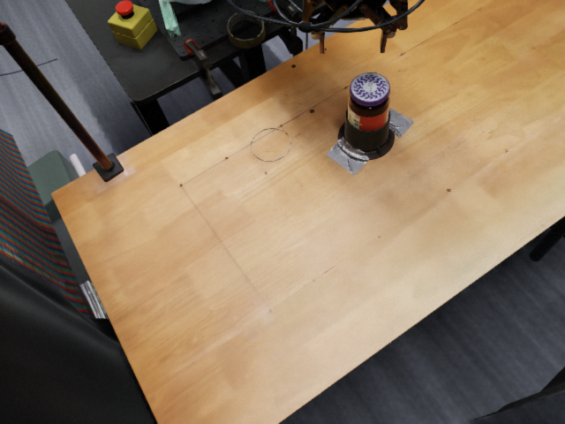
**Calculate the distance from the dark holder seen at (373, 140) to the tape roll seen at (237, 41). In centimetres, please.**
42.0

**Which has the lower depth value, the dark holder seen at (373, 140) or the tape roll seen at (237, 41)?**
dark holder

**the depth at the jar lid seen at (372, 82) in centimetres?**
78.9

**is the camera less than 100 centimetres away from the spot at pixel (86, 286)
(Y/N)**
N

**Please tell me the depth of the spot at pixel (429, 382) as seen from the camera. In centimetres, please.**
148.3

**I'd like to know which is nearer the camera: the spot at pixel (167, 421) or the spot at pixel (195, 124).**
spot at pixel (167, 421)

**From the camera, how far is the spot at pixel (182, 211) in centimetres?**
86.9

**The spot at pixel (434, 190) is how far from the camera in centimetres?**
83.3

